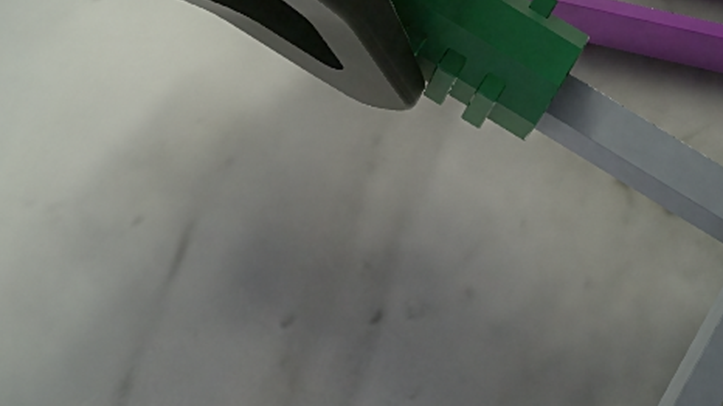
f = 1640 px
### which one closer to camera, pixel (x=312, y=228) or pixel (x=328, y=22)?
Pixel (x=328, y=22)

### What distance separates pixel (x=196, y=293) from the camera?
Approximately 329 mm

### More than 200 mm between the camera and pixel (x=272, y=185)? Answer yes or no.
Yes

